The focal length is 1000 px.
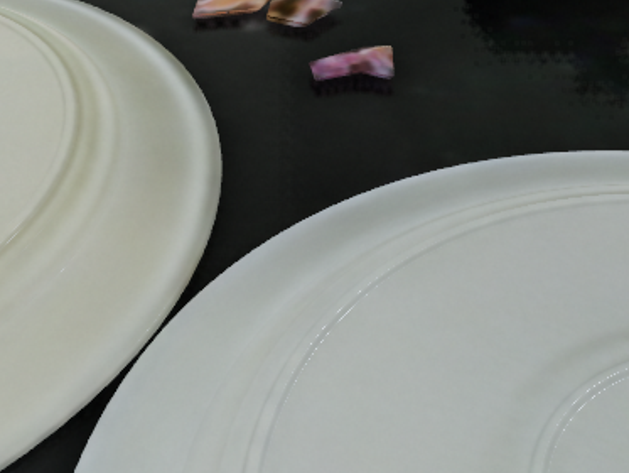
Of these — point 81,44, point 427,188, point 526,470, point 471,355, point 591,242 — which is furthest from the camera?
point 81,44

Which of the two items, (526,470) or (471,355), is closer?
(526,470)

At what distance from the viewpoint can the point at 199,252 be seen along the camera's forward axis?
11.68 inches

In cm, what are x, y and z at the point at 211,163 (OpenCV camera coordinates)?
(-3.4, -2.4, 32.9)

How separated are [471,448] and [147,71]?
20.4 centimetres

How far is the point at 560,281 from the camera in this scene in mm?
265

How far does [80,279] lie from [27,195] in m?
0.03

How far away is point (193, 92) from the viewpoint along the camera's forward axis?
36.3 cm

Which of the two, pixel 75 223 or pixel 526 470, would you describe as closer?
pixel 526 470

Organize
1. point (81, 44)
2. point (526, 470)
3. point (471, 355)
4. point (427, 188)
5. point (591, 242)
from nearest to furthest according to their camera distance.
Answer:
point (526, 470) < point (471, 355) < point (591, 242) < point (427, 188) < point (81, 44)

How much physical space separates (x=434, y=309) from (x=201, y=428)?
66mm

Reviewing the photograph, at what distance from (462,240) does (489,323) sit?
1.26 inches

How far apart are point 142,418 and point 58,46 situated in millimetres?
170

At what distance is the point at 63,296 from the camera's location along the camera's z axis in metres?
0.27

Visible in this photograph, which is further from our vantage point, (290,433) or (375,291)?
(375,291)

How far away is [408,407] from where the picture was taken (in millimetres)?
232

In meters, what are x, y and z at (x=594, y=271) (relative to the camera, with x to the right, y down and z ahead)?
(0.074, 0.009, 0.268)

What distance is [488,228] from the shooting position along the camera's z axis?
281 millimetres

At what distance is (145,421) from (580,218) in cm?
13.2

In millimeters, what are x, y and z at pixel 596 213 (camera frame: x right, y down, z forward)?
(79, -6, 286)

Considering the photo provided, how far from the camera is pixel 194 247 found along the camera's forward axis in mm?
297

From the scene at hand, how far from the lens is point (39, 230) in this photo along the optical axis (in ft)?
0.93

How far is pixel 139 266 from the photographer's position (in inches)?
11.30
